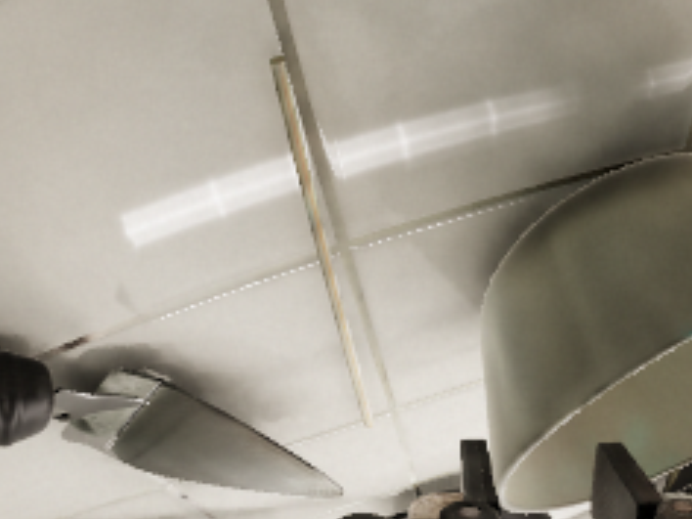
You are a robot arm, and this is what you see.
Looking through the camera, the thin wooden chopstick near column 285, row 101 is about 13.5 cm away.
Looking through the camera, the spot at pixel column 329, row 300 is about 19.5 cm away.
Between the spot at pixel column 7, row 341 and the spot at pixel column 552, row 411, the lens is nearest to the spot at pixel column 552, row 411.
